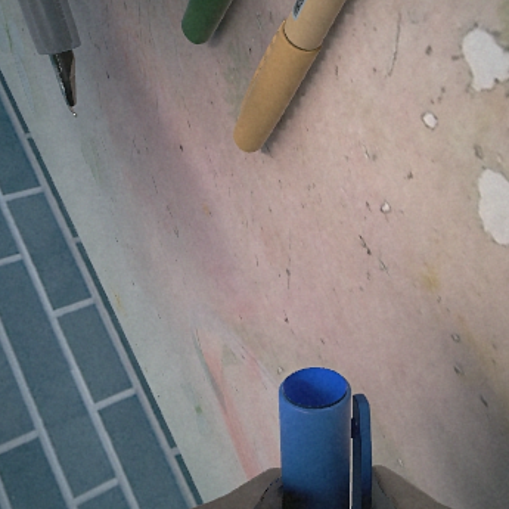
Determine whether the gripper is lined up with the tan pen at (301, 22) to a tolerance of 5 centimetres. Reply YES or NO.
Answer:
NO
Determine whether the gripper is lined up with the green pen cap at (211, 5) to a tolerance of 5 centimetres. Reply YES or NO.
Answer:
NO
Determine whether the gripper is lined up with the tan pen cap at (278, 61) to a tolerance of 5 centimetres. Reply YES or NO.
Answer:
NO
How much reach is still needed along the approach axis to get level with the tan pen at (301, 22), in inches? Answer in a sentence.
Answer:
The remaining forward travel before the fingers are even with the tan pen at (301, 22) is 2.6 inches.
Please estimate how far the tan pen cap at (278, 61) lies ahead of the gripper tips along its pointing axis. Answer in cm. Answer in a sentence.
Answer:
The along-axis distance from the fingertips to the tan pen cap at (278, 61) works out to 7.7 centimetres.
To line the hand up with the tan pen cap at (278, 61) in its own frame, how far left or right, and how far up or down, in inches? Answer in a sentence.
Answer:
The alignment correction needed for the tan pen cap at (278, 61) in the gripper's own frame is 0.6 inches left and 3.8 inches up.
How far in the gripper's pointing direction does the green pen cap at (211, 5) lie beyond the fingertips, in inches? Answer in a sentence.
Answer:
The fingertips would come level with the green pen cap at (211, 5) after a forward move of 4.3 inches.
